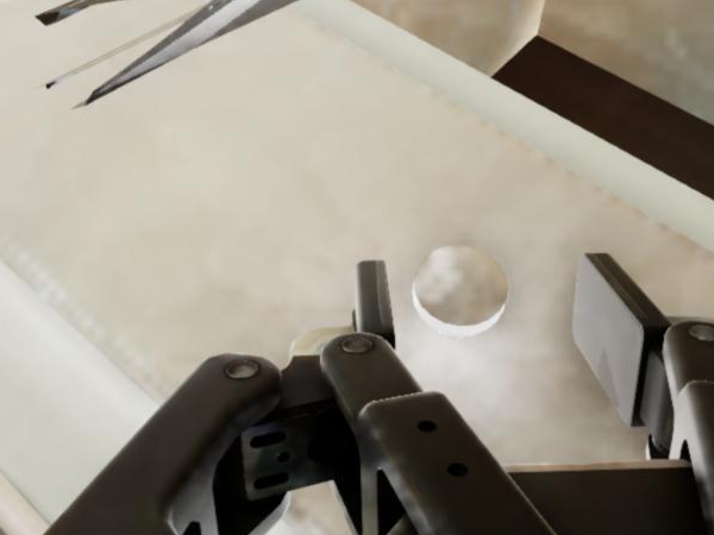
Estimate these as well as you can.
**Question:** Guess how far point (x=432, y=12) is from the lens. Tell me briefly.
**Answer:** Around 52.8 centimetres.

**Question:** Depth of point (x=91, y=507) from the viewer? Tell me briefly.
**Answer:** Its depth is about 8.9 centimetres.

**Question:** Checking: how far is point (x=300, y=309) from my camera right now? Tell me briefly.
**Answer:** It's about 19.1 centimetres away.

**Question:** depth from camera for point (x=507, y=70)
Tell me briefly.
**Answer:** About 68.3 centimetres.

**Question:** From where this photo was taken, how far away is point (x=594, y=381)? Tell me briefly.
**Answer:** The camera is 17.9 centimetres from point (x=594, y=381).

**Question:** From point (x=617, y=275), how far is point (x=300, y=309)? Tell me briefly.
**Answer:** Estimated: 7.9 centimetres.

